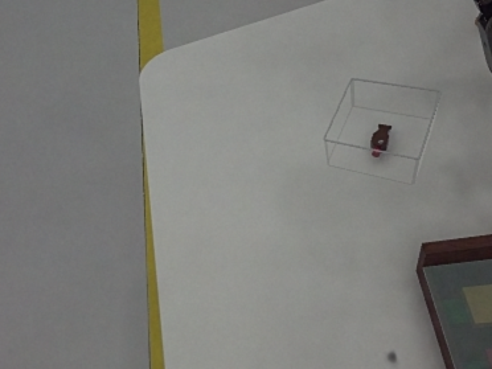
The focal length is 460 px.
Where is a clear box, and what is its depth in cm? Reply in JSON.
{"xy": [369, 98], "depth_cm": 50.3}
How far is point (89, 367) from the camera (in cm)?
112.4
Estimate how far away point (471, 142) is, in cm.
46.2
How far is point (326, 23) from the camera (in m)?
0.627
